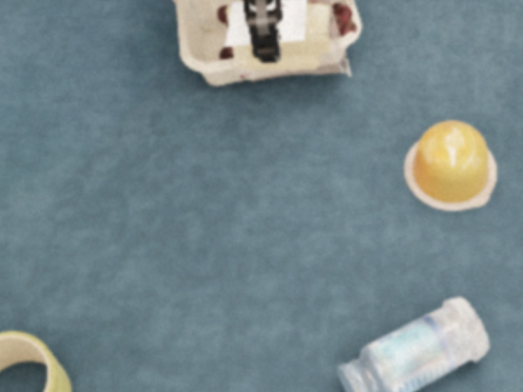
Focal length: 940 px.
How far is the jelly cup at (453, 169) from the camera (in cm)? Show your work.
True span ≈ 9.1 cm
Endpoints: (421, 137), (486, 202)
Span in the image = √((486 - 421)² + (202 - 137)²) = 92 px
Depth = focal length × true span / span in the image = 940 × 9.1 / 92 = 93.0 cm
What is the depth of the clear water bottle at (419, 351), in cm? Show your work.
True span ≈ 9.2 cm
Endpoints: (383, 370), (481, 320)
Span in the image = √((481 - 383)² + (370 - 320)²) = 110 px
Depth = focal length × true span / span in the image = 940 × 9.2 / 110 = 78.6 cm
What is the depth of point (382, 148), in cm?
95.1
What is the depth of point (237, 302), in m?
0.856
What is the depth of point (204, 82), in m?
1.003
